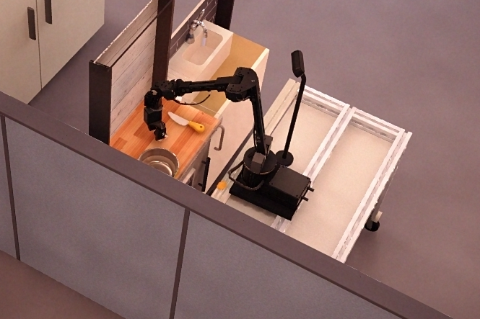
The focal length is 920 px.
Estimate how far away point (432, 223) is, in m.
3.336
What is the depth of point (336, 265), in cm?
228.2
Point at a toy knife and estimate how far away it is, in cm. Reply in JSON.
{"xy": [173, 117], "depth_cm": 282.1}
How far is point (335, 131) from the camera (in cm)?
288.3
